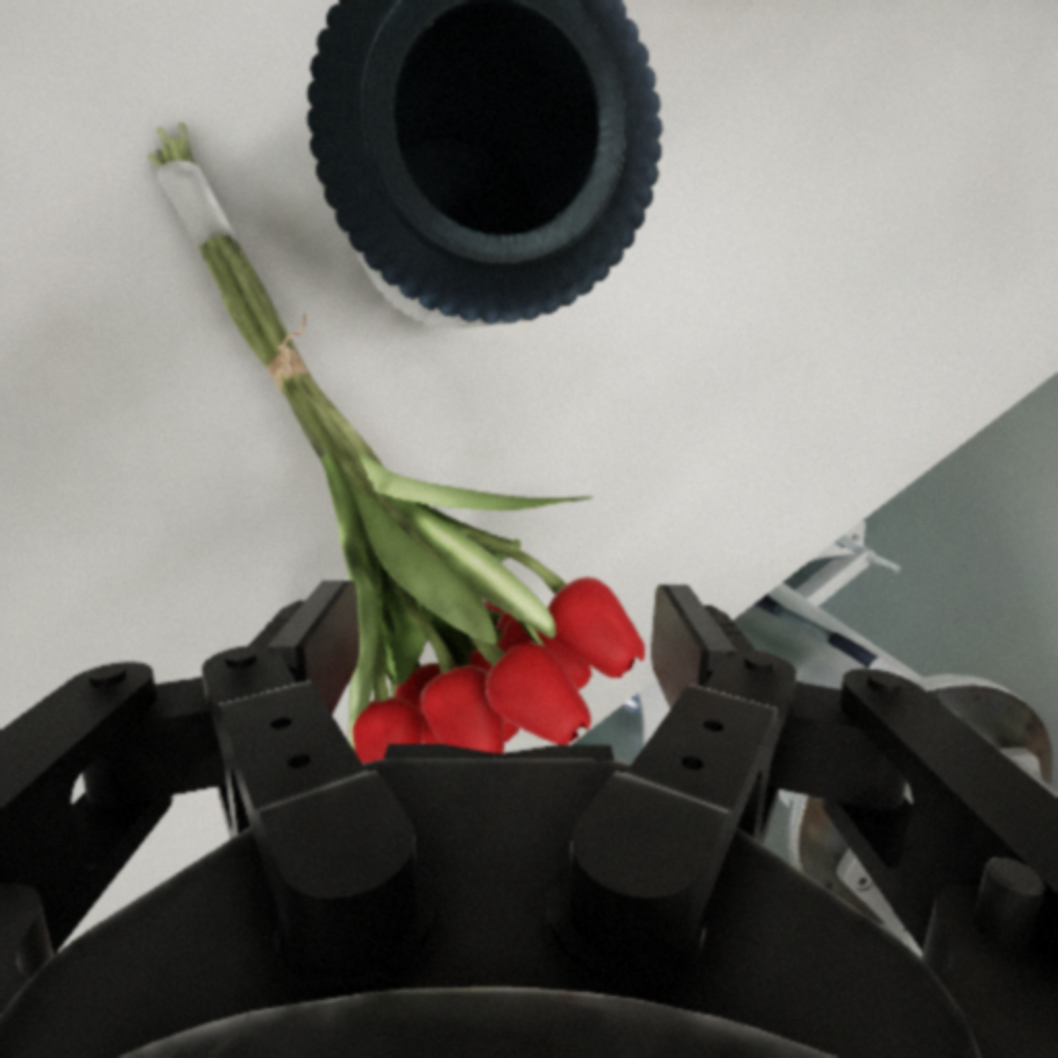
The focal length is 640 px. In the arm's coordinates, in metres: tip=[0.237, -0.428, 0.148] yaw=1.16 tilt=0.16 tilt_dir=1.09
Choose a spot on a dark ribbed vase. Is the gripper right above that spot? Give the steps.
Dark ribbed vase: pixel (410, 114)
Going straight down, the gripper lands at: (447, 449)
Gap right in the picture ≈ -0.018 m
Gap up in the picture ≈ 0.156 m
Picture right, in the arm's axes = (cos(yaw), sin(yaw)) = (cos(1.16), sin(1.16)) = (0.399, 0.917)
Picture up, in the arm's axes = (-sin(yaw), cos(yaw)) = (-0.917, 0.399)
Move = gap right × picture right + gap up × picture up = -0.018 × (0.399, 0.917) + 0.156 × (-0.917, 0.399) = (-0.150, 0.046) m
New position = tip + move = (0.237, -0.428) + (-0.150, 0.046) = (0.087, -0.382) m
Distance to move = √((-0.150)² + 0.046²) = 0.157 m
Lined up (within 0.02 m)? 0.157 ≥ 0.02, so no
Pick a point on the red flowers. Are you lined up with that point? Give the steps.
Red flowers: pixel (401, 571)
Going straight down, the gripper lands at: (447, 449)
Gap right in the picture ≈ -0.027 m
Gap up in the picture ≈ -0.033 m
Picture right, in the arm's axes = (cos(yaw), sin(yaw)) = (cos(1.16), sin(1.16)) = (0.399, 0.917)
Picture up, in the arm's axes = (-sin(yaw), cos(yaw)) = (-0.917, 0.399)
Move = gap right × picture right + gap up × picture up = -0.027 × (0.399, 0.917) + (-0.033) × (-0.917, 0.399) = (0.019, -0.038) m
New position = tip + move = (0.237, -0.428) + (0.019, -0.038) = (0.256, -0.466) m
Distance to move = √(0.019² + (-0.038)²) = 0.042 m
Lined up (within 0.02 m)? 0.042 ≥ 0.02, so no
